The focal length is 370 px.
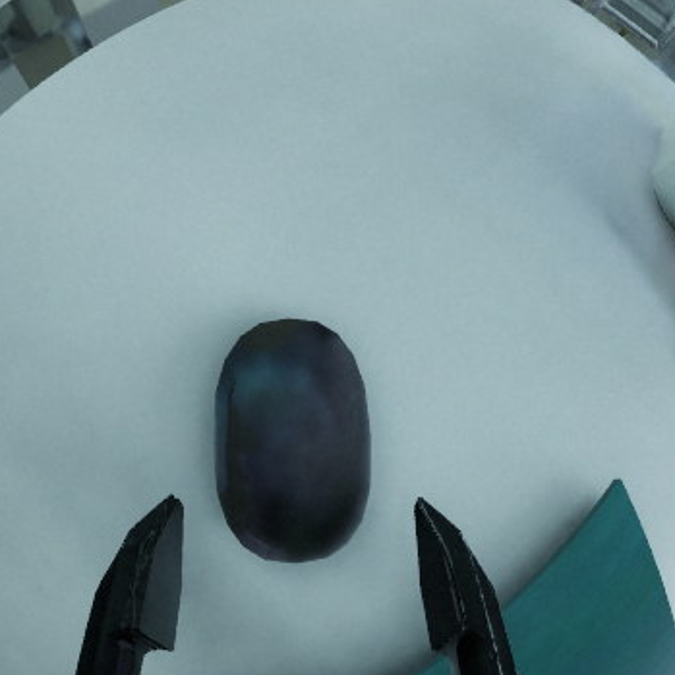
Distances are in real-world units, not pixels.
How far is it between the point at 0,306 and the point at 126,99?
180mm

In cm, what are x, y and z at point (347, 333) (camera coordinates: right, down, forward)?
(0.5, -0.2, 17.5)

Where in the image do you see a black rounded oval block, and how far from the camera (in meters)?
[267, 424], 0.124 meters

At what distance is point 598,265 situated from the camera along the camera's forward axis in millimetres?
208

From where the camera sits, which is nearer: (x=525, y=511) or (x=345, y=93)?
(x=525, y=511)

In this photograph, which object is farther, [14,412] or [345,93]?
[345,93]

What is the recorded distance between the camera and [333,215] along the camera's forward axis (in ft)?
0.633

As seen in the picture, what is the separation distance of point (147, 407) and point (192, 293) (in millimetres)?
60

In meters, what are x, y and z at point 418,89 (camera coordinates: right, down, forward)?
(0.067, -0.187, 0.236)

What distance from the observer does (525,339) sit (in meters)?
0.185

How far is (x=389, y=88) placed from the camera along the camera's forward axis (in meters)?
0.233

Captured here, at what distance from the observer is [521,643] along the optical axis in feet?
0.391

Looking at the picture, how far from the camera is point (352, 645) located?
13.3 cm

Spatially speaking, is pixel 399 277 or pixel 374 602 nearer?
pixel 374 602

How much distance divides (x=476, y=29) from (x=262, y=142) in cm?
30.7

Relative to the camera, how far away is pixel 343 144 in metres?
0.210

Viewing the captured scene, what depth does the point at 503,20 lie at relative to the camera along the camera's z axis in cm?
31.3

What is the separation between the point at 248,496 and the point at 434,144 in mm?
229
